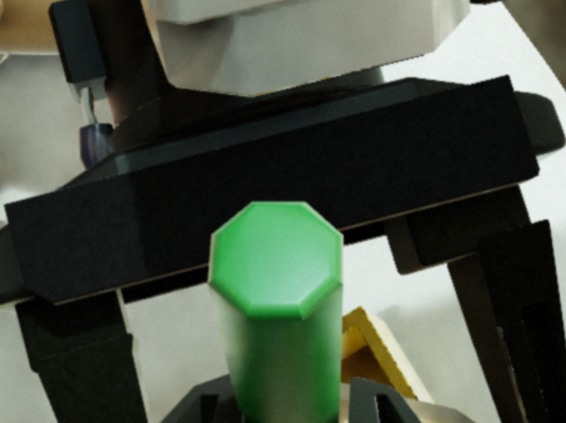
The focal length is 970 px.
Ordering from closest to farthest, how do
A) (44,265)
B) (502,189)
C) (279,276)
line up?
(279,276) < (44,265) < (502,189)

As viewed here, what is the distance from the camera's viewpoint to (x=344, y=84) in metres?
0.19

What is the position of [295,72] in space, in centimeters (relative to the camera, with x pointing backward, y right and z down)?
(-11.5, 0.1, -1.7)

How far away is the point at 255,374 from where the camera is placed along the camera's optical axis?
0.11m

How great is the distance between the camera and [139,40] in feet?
0.62

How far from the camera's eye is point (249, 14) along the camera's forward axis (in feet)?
0.36

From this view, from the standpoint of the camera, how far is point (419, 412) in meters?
0.21

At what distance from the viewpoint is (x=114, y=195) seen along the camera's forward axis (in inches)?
7.10

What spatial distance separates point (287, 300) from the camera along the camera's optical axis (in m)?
0.10

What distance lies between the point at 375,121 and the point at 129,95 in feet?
0.16

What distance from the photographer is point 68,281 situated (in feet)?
0.58

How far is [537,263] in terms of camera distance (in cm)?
19.9

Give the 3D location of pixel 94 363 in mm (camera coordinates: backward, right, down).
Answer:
(-187, -36, 29)

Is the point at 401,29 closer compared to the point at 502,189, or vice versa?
the point at 401,29

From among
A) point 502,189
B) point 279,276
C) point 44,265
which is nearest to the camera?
point 279,276

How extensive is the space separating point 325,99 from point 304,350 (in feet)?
0.30

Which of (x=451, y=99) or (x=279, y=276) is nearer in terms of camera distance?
(x=279, y=276)

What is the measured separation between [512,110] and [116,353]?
91 millimetres

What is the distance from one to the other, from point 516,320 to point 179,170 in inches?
2.99

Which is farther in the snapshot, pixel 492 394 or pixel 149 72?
pixel 492 394

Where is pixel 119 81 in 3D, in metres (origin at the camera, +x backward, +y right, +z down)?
(-0.195, -0.033, -0.026)

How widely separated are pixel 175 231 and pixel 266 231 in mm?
81

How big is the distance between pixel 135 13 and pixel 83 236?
4.5 cm
